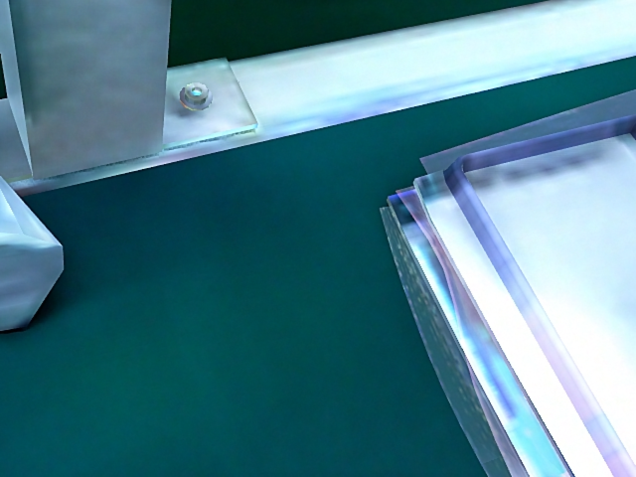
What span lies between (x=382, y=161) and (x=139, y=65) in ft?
0.34

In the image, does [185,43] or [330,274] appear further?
[185,43]

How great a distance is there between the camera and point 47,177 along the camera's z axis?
12.14 inches

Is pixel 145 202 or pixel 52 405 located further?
pixel 145 202

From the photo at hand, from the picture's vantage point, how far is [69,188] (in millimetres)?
308

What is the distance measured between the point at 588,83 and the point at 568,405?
174 millimetres

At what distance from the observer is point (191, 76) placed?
13.47 inches

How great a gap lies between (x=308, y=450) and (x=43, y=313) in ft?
0.32

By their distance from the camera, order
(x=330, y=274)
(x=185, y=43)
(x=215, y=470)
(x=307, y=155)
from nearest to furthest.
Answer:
(x=215, y=470), (x=330, y=274), (x=307, y=155), (x=185, y=43)

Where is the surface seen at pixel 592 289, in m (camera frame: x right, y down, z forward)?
(0.092, 0.017, 0.290)

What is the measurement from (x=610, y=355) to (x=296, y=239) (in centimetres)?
11.3

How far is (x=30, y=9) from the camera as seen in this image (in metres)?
0.24

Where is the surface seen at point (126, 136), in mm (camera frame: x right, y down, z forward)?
(-68, -36, 308)

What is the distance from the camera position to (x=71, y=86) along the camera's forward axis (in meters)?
0.28

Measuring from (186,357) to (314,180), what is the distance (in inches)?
3.44

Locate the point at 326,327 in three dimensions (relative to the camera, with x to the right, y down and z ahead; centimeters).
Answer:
(0.3, 3.0, 29.5)

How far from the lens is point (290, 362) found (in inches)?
11.25

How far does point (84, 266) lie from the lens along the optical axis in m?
0.29

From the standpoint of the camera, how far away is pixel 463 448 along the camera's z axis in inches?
11.01

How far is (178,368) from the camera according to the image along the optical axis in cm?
27.8

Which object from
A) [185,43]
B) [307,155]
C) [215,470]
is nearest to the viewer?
[215,470]

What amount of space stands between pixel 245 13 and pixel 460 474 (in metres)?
0.23

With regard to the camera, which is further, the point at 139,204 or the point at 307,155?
the point at 307,155
